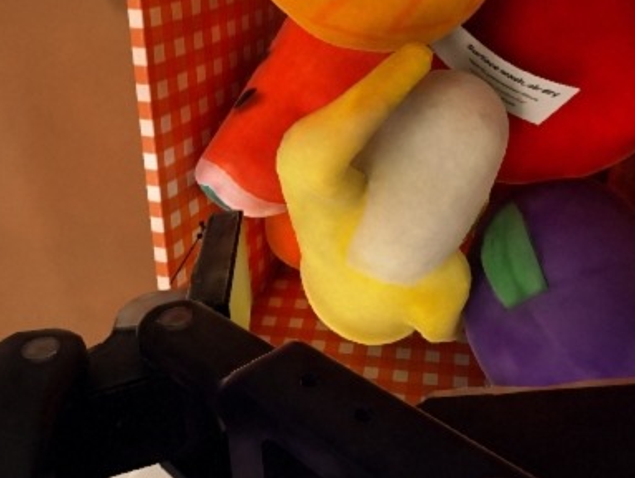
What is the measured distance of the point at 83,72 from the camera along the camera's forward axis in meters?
0.306

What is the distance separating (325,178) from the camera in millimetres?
192

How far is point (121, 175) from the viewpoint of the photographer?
12.49 inches

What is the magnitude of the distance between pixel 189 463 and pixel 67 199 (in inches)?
8.34

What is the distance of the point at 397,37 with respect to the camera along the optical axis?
0.661 ft

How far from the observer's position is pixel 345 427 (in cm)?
8.5

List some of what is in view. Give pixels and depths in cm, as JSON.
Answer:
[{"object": "banana", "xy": [397, 223], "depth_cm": 21.1}]

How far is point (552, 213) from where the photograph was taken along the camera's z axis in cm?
23.3

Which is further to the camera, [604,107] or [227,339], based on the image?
[604,107]

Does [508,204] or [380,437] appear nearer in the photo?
[380,437]

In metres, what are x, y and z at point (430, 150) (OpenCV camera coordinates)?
(0.029, -0.023, 0.200)

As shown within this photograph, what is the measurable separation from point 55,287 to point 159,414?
21.5cm

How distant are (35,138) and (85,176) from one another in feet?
0.077

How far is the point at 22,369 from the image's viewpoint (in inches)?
4.15

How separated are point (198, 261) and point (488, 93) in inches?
4.14

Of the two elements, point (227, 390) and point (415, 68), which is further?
point (415, 68)

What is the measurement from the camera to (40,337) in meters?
0.111

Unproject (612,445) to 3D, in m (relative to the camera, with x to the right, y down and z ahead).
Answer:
(0.035, 0.024, 0.091)
